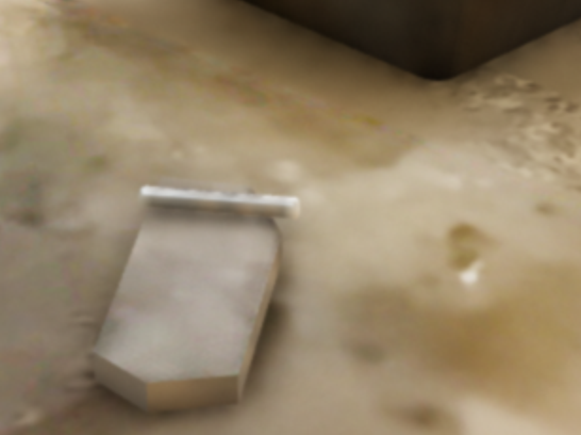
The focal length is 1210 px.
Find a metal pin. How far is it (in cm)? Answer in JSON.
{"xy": [159, 200], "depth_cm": 40.6}
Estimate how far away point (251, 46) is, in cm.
55.5
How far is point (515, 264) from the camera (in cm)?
41.4
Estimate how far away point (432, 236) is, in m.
0.426
